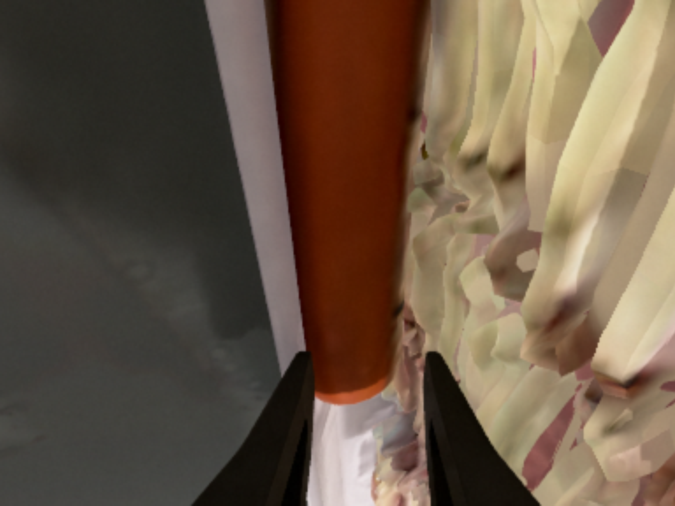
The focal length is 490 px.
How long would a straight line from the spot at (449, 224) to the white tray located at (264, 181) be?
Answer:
0.038 m
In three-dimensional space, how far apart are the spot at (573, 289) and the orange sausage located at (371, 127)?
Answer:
0.045 m
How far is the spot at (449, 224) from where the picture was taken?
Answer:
0.098 m
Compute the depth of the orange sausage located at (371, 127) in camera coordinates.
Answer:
0.087 m
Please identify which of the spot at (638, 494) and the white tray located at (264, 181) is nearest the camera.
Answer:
The spot at (638, 494)
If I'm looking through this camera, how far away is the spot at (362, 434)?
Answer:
0.202 m
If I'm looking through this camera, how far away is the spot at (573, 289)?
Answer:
0.059 m
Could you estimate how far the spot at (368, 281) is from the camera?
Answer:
0.111 m
